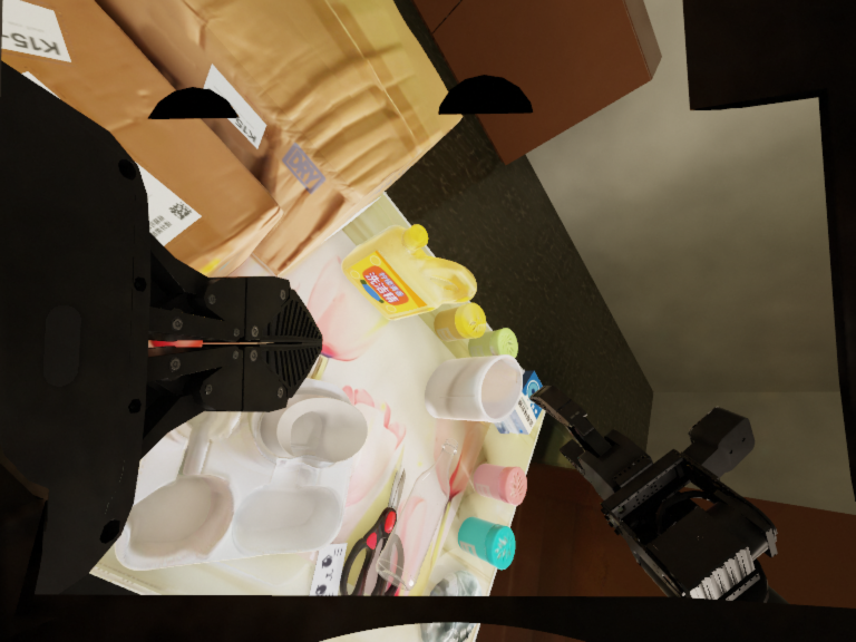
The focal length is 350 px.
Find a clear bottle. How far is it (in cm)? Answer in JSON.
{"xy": [390, 566], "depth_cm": 45.6}
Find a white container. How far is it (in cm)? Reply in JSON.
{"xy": [479, 392], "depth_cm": 52.2}
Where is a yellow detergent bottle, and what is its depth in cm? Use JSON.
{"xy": [388, 269], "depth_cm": 47.8}
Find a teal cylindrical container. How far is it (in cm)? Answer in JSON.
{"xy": [469, 534], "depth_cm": 60.1}
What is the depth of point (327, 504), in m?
0.45
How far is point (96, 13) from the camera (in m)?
0.26
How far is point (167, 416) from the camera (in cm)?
10.0
